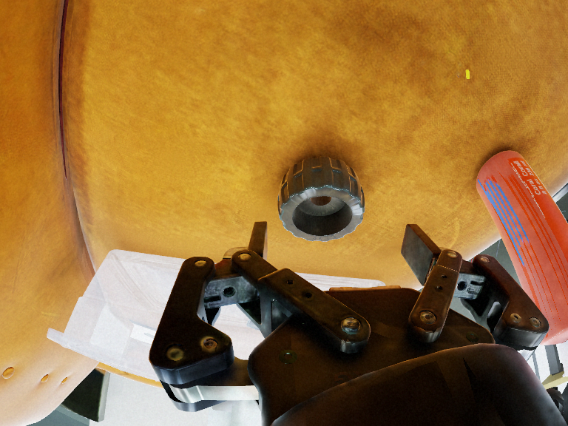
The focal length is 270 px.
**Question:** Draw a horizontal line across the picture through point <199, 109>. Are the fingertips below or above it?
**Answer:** Below

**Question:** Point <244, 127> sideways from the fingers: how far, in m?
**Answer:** Left by 0.057 metres

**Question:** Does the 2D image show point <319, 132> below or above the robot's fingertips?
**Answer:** Above

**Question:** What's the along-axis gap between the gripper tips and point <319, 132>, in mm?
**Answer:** Roughly 19 millimetres

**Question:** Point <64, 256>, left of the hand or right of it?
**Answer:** Left

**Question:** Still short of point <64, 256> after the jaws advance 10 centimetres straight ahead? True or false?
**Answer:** False

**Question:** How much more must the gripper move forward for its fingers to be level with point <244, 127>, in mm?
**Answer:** Roughly 19 millimetres

